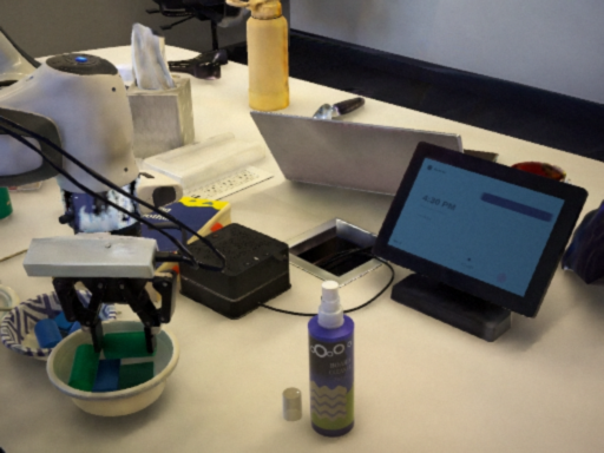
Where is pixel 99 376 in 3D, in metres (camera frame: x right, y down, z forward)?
(-0.240, 0.179, 1.032)

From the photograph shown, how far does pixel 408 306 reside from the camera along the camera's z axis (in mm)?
1212

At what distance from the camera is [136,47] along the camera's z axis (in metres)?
1.696

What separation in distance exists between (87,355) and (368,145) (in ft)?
1.901

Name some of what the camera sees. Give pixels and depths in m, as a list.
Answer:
- spray bottle (339, 405): 0.955 m
- tablet (488, 264): 1.141 m
- water bottle (267, 41): 1.875 m

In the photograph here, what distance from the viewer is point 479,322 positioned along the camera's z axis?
1.139m

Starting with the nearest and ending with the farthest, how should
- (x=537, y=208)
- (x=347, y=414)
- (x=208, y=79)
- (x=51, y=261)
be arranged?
(x=51, y=261) < (x=347, y=414) < (x=537, y=208) < (x=208, y=79)

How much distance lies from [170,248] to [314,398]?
1.367 ft

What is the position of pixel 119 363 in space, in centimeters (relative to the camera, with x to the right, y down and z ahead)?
(-22.1, 16.7, 105.4)

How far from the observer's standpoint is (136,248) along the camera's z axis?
88.5 centimetres

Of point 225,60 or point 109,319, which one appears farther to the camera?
point 225,60

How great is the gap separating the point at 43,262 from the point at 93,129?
0.474 ft

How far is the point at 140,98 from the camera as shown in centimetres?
166.4

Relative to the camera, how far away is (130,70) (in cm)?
215.5

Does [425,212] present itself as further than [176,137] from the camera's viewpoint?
No

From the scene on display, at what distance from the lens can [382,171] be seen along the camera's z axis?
1456 millimetres

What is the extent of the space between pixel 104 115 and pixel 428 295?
0.540 metres

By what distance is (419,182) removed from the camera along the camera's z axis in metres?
1.235
